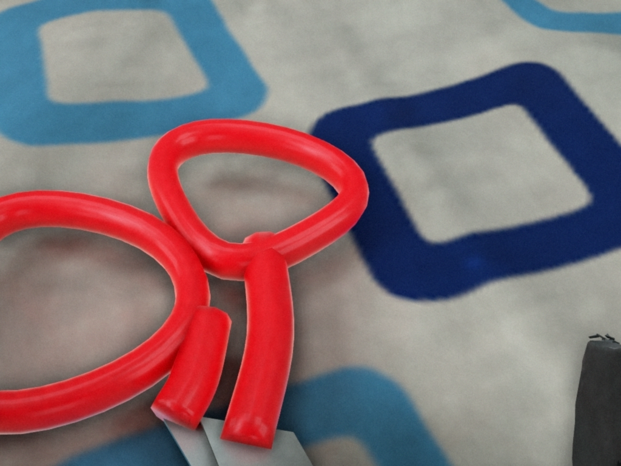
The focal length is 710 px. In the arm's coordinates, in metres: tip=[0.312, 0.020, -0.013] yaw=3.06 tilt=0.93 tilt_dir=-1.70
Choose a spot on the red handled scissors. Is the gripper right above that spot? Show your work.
Red handled scissors: pixel (193, 339)
Going straight down, the gripper lands at: (247, 426)
Error right in the picture ≈ -0.007 m
Error up in the picture ≈ 0.007 m
Picture right, in the arm's axes = (cos(yaw), sin(yaw)) = (cos(3.06), sin(3.06)) = (-0.997, 0.082)
Picture up, in the arm's axes = (-sin(yaw), cos(yaw)) = (-0.082, -0.997)
Move = error right × picture right + error up × picture up = -0.007 × (-0.997, 0.082) + 0.007 × (-0.082, -0.997) = (0.006, -0.008) m
Goal = tip + move = (0.312, 0.020) + (0.006, -0.008) = (0.318, 0.012) m
Distance to move = √(0.006² + (-0.008)²) = 0.010 m
Lined up (within 0.02 m)? 0.010 < 0.02, so yes
